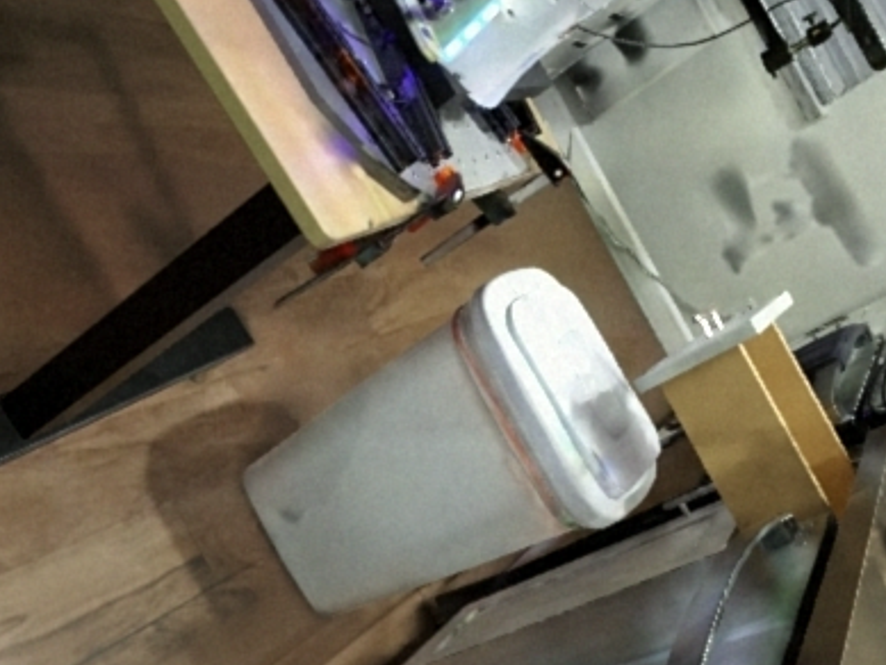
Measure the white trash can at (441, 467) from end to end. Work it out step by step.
Physical size ≈ 63.6 cm
Endpoints: (283, 562), (617, 362)
Size in pixels = sqrt((617 - 283)^2 + (562 - 362)^2) = 389 px
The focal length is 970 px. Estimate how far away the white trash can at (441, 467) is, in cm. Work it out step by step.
Depth = focal length * physical size / size in pixels = 970 * 63.6 / 389 = 158.6 cm
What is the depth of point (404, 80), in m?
0.951
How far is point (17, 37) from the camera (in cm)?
168.4
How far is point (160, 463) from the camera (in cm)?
152.3
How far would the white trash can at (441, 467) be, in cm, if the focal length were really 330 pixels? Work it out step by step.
Depth = focal length * physical size / size in pixels = 330 * 63.6 / 389 = 54.0 cm
